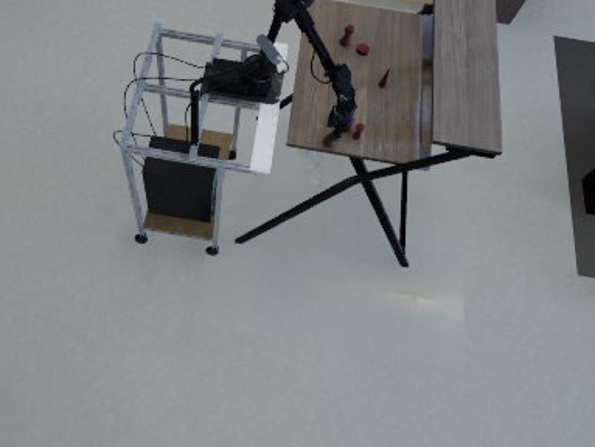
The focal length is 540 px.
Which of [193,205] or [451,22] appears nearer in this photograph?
[451,22]

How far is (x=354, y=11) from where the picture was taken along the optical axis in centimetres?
197.3

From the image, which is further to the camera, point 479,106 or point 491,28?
point 491,28

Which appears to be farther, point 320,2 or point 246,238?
point 246,238

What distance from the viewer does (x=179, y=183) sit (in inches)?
73.67

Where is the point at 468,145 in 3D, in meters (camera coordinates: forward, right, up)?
(1.618, 0.475, 0.218)

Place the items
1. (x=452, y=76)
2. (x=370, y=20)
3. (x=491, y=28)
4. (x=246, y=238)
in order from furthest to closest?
(x=246, y=238) → (x=370, y=20) → (x=491, y=28) → (x=452, y=76)

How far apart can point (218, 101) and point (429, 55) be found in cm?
73.1

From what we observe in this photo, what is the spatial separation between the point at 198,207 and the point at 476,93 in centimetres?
99.4

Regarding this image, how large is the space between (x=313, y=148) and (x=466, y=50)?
567mm

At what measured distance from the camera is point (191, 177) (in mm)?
1851

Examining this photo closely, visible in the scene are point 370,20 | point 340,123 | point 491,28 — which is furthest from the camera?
point 370,20

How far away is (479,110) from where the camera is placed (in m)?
1.682

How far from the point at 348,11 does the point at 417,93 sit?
397 millimetres

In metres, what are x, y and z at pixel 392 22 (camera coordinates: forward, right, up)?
(1.976, 0.318, 0.690)

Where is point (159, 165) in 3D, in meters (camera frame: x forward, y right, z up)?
(1.851, -0.480, 0.202)

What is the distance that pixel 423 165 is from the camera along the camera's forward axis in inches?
65.96

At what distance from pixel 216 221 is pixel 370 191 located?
55.5cm

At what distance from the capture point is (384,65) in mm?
1880

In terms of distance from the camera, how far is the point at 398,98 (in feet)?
5.989

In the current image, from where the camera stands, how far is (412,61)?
1.908 meters

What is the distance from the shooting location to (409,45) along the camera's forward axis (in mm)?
1938

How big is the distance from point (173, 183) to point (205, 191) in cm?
11.7
